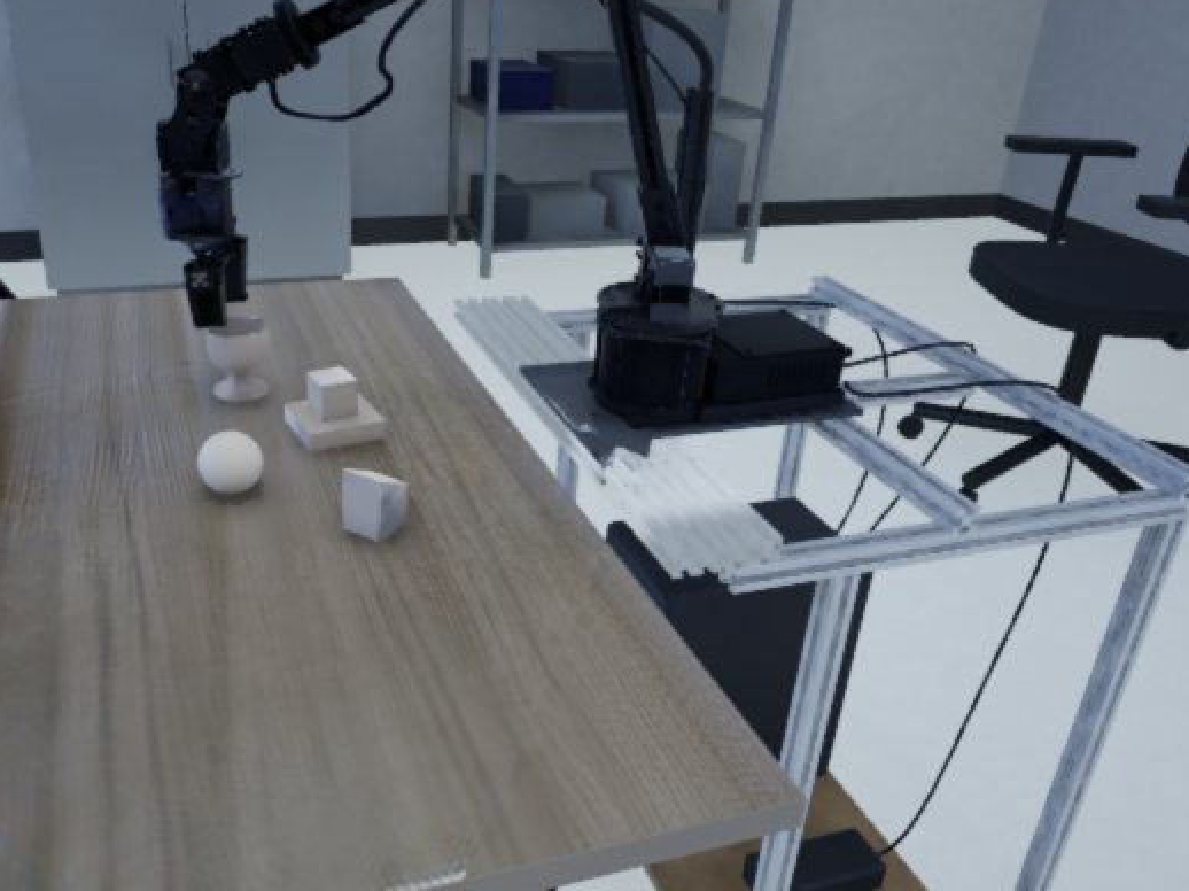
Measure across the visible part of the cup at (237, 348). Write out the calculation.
Real span ≈ 7.1 cm
Endpoints: (237, 316), (237, 401)
Span in the image = 401 - 316 = 85 px
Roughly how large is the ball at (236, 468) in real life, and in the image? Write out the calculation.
Real span ≈ 4.0 cm
Endpoints: (208, 440), (252, 484)
Span in the image = √((252 - 208)² + (484 - 440)²) = 62 px
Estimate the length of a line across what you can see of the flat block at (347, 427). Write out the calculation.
Real span ≈ 6.5 cm
Endpoints: (298, 436), (385, 421)
Span in the image = √((385 - 298)² + (436 - 421)²) = 88 px
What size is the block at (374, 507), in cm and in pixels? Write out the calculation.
Real span ≈ 4.5 cm
Endpoints: (374, 473), (374, 541)
Span in the image = 541 - 473 = 68 px
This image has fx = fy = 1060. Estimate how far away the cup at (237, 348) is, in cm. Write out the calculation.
Depth = focal length × real span / span in the image = 1060 × 7.1 / 85 = 88.5 cm
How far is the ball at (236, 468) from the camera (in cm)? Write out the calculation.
Depth = focal length × real span / span in the image = 1060 × 4.0 / 62 = 68.4 cm
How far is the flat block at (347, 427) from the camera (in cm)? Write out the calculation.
Depth = focal length × real span / span in the image = 1060 × 6.5 / 88 = 78.3 cm
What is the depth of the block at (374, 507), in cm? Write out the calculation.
Depth = focal length × real span / span in the image = 1060 × 4.5 / 68 = 70.1 cm
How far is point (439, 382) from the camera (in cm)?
90.8
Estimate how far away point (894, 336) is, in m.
1.097
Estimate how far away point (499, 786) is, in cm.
48.8
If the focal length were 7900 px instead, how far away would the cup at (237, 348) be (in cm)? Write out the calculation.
Depth = focal length × real span / span in the image = 7900 × 7.1 / 85 = 659.9 cm
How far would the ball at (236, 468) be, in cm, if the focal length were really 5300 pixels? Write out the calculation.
Depth = focal length × real span / span in the image = 5300 × 4.0 / 62 = 341.9 cm
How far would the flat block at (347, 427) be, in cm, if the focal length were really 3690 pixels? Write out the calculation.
Depth = focal length × real span / span in the image = 3690 × 6.5 / 88 = 272.6 cm
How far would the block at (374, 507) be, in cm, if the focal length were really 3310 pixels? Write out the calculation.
Depth = focal length × real span / span in the image = 3310 × 4.5 / 68 = 219.0 cm
